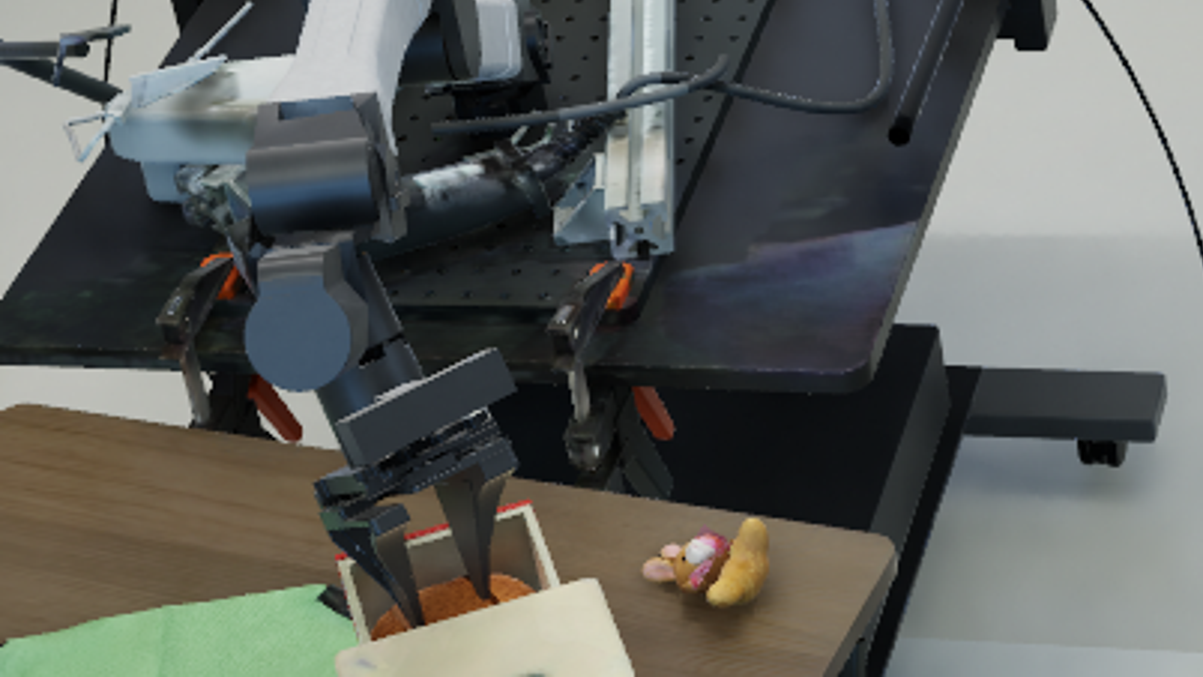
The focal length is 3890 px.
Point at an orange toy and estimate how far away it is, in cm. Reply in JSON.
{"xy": [743, 567], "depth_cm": 223.6}
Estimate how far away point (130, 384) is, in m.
3.751
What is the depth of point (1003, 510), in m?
3.412
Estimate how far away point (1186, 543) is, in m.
3.341
